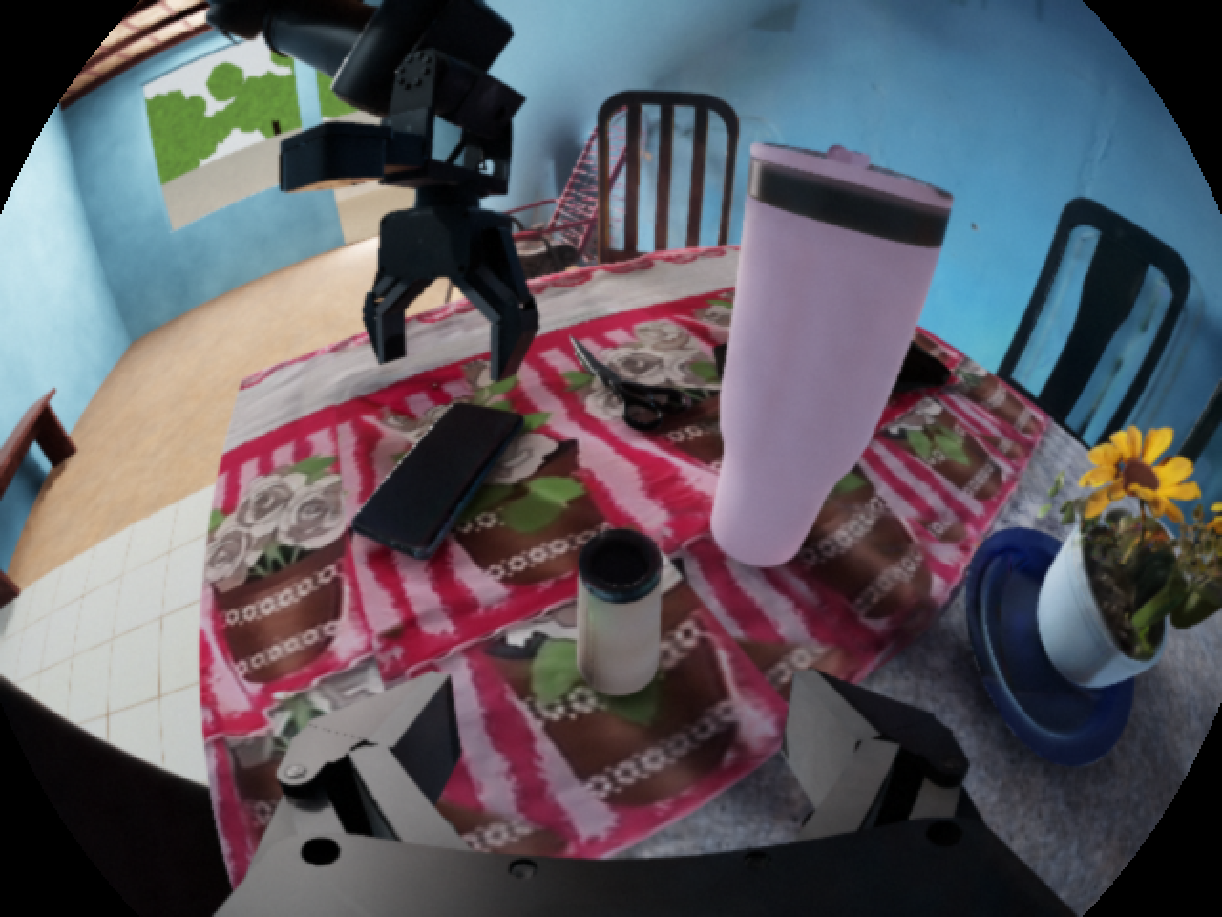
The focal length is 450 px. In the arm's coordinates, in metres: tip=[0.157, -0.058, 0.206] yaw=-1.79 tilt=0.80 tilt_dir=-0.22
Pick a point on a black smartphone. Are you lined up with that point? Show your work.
Black smartphone: at (470, 446)
Where the gripper would land if lowered straight down: (617, 757)
Error right in the picture ≈ -0.118 m
Error up in the picture ≈ 0.229 m
Picture right, in the arm's axes = (cos(yaw), sin(yaw)) = (cos(-1.79), sin(-1.79)) = (-0.217, -0.976)
Picture up, in the arm's axes = (-sin(yaw), cos(yaw)) = (0.976, -0.217)
Move = error right · picture right + error up · picture up = -0.118 · (-0.217, -0.976) + 0.229 · (0.976, -0.217) = (0.249, 0.065) m
Target = tip + move = (0.157, -0.058) + (0.249, 0.065) = (0.406, 0.007) m
Distance to move = √(0.249² + 0.065²) = 0.257 m
Lined up (within 0.02 m)? 0.257 ≥ 0.02, so no
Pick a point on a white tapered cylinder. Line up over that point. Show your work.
White tapered cylinder: at (621, 572)
Where the gripper would land if lowered straight down: (617, 757)
Error right in the picture ≈ 0.001 m
Error up in the picture ≈ 0.067 m
Picture right, in the arm's axes = (cos(yaw), sin(yaw)) = (cos(-1.79), sin(-1.79)) = (-0.217, -0.976)
Picture up, in the arm's axes = (-sin(yaw), cos(yaw)) = (0.976, -0.217)
Move = error right · picture right + error up · picture up = 0.001 · (-0.217, -0.976) + 0.067 · (0.976, -0.217) = (0.065, -0.016) m
Target = tip + move = (0.157, -0.058) + (0.065, -0.016) = (0.222, -0.074) m
Distance to move = √(0.065² + (-0.016)²) = 0.067 m
Lined up before the move (within 0.02 m)? 0.067 ≥ 0.02, so no
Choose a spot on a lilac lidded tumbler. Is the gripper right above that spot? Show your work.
Lilac lidded tumbler: at (789, 442)
Where the gripper would land if lowered straight down: (617, 757)
Error right in the picture ≈ 0.079 m
Error up in the picture ≈ 0.111 m
Picture right, in the arm's axes = (cos(yaw), sin(yaw)) = (cos(-1.79), sin(-1.79)) = (-0.217, -0.976)
Picture up, in the arm's axes = (-sin(yaw), cos(yaw)) = (0.976, -0.217)
Move = error right · picture right + error up · picture up = 0.079 · (-0.217, -0.976) + 0.111 · (0.976, -0.217) = (0.091, -0.101) m
Target = tip + move = (0.157, -0.058) + (0.091, -0.101) = (0.248, -0.159) m
Distance to move = √(0.091² + (-0.101)²) = 0.136 m
Lined up (within 0.02 m)? 0.136 ≥ 0.02, so no
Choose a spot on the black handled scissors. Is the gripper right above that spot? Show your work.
Black handled scissors: at (600, 373)
Where the gripper would land if lowered straight down: (617, 757)
Error right in the picture ≈ -0.014 m
Error up in the picture ≈ 0.340 m
Picture right, in the arm's axes = (cos(yaw), sin(yaw)) = (cos(-1.79), sin(-1.79)) = (-0.217, -0.976)
Picture up, in the arm's axes = (-sin(yaw), cos(yaw)) = (0.976, -0.217)
Move = error right · picture right + error up · picture up = -0.014 · (-0.217, -0.976) + 0.340 · (0.976, -0.217) = (0.335, -0.060) m
Target = tip + move = (0.157, -0.058) + (0.335, -0.060) = (0.492, -0.118) m
Distance to move = √(0.335² + (-0.060)²) = 0.340 m
Lined up (within 0.02 m)? 0.340 ≥ 0.02, so no
